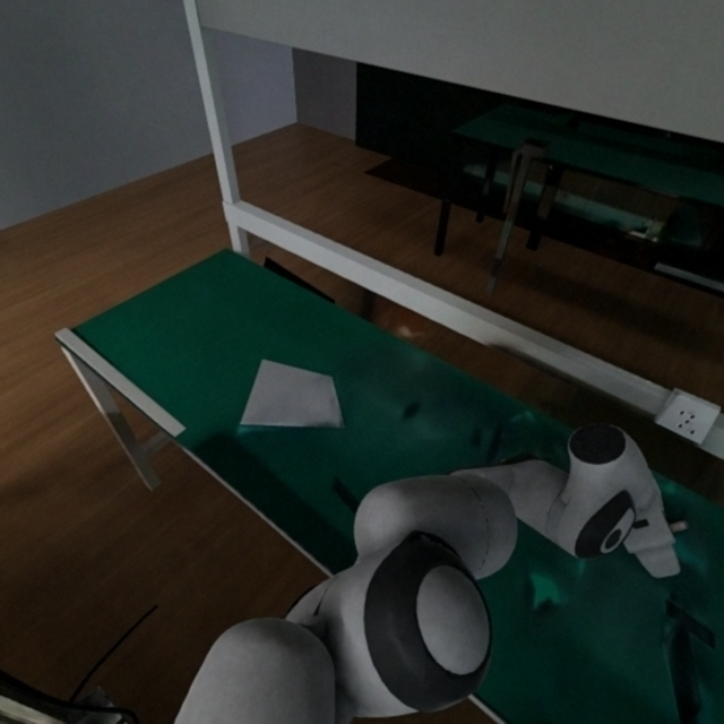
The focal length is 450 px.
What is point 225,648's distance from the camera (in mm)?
305

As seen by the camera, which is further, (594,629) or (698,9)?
(594,629)

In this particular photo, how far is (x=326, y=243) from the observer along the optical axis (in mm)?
1200

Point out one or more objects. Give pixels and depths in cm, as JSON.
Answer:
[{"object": "sheet", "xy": [267, 397], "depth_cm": 101.5}]

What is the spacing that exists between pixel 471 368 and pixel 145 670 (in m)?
1.618

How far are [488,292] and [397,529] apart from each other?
7.382ft

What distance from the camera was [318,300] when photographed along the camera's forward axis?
1.269 meters

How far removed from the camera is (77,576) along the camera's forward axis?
1.423 meters

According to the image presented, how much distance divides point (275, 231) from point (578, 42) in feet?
2.779

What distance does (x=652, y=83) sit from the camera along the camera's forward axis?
60.6cm

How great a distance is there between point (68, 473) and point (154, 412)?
3.246 ft

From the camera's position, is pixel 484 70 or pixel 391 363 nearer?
pixel 484 70

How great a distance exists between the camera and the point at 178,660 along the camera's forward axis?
1274 millimetres

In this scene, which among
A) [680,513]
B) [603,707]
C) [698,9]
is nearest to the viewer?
[698,9]

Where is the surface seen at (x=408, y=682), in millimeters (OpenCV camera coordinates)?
(30, 207, 293)

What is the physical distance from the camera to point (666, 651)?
688 millimetres

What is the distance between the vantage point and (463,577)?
1.109ft

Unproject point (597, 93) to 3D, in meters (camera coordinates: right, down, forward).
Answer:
(0.337, -0.384, 0.649)
